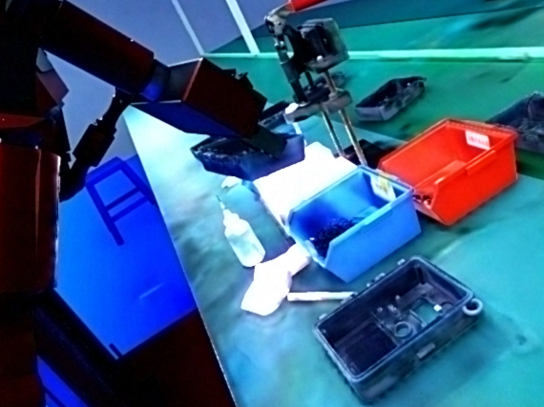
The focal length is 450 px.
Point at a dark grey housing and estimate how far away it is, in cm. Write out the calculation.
Position in the image: (356, 320)
Edge pixels: (337, 365), (454, 277)
Size in the image = sqrt((454 - 337)^2 + (365 - 277)^2) = 146 px
True size: about 13.8 cm
Depth = focal length * true size / size in the image = 450 * 13.8 / 146 = 42.5 cm
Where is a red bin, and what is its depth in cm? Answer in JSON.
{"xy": [468, 153], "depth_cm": 63.8}
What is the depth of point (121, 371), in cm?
108.3
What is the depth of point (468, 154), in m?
0.639
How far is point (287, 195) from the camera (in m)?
0.727
